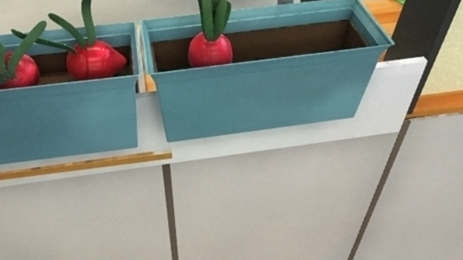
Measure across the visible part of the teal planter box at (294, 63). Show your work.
Actual span ≈ 24.5 cm
Edge pixels: (154, 81), (384, 52)
Apparent span = √((384 - 154)² + (81 - 52)²) = 232 px
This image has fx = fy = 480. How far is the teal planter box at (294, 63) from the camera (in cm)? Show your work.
Distance from the camera = focal length × actual span / apparent span = 480 × 24.5 / 232 = 50.7 cm
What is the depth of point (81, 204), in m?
0.679
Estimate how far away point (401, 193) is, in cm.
79.3
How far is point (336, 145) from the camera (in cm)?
67.6
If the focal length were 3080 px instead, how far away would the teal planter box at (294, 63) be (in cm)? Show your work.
Distance from the camera = focal length × actual span / apparent span = 3080 × 24.5 / 232 = 325.3 cm
